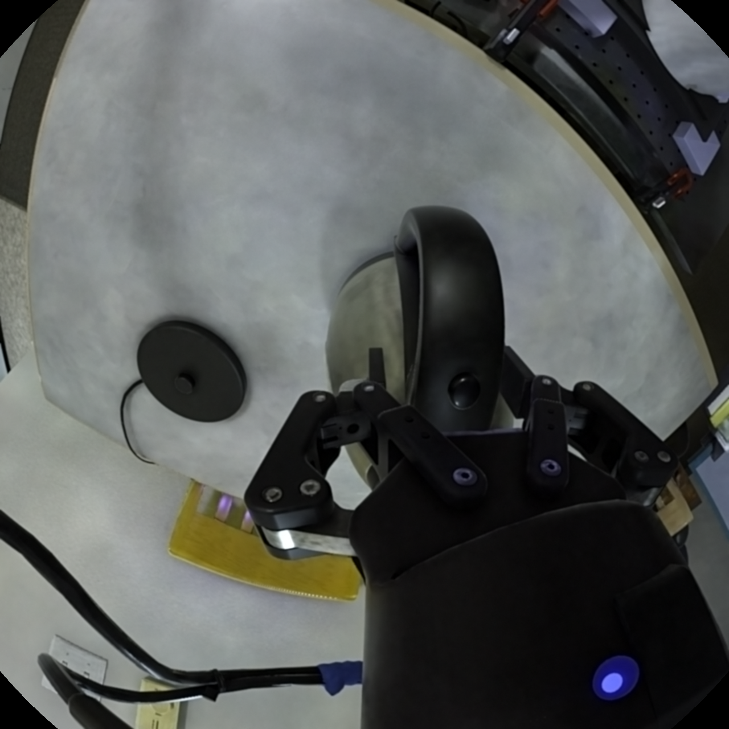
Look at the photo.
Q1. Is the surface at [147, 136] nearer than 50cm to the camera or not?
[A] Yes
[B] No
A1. [A]

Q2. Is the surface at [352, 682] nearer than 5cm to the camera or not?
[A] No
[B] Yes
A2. [A]

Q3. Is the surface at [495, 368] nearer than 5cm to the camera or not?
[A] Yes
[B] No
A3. [B]

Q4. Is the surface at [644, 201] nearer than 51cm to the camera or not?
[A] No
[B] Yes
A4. [B]

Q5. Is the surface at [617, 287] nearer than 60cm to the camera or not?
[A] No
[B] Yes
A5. [B]

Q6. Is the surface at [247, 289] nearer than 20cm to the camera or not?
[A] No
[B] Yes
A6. [A]

